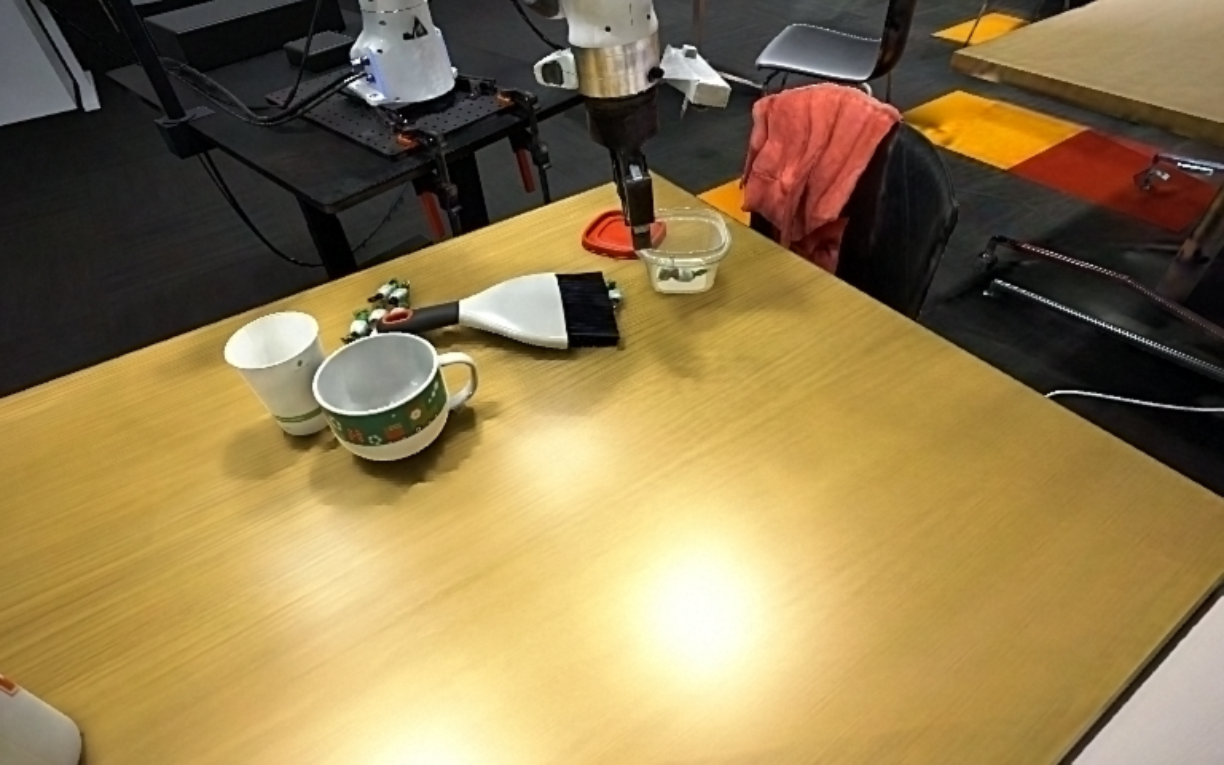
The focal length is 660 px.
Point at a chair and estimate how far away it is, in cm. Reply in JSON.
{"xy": [832, 50], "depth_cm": 232.9}
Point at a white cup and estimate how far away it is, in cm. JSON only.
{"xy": [282, 357], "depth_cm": 71.1}
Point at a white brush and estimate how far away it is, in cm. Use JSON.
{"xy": [587, 311], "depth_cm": 80.4}
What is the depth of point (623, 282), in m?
0.88
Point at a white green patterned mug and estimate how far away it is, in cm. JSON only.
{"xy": [384, 421], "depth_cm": 60.7}
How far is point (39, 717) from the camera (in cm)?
44.7
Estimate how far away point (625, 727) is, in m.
0.47
